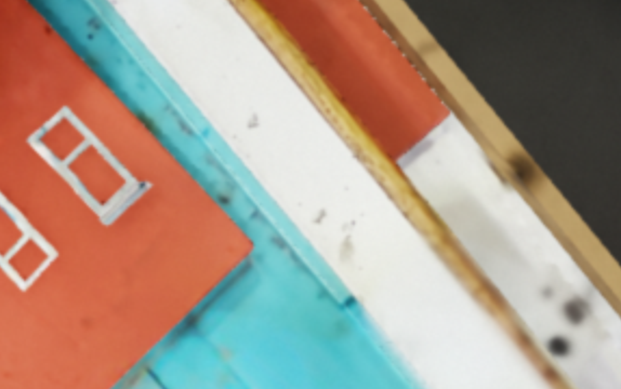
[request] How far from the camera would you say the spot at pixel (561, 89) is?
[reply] 33.3 in
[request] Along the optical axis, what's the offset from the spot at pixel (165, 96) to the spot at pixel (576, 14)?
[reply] 20.5 in
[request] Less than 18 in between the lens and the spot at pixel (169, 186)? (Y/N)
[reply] Y
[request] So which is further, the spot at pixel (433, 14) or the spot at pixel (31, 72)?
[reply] The spot at pixel (433, 14)
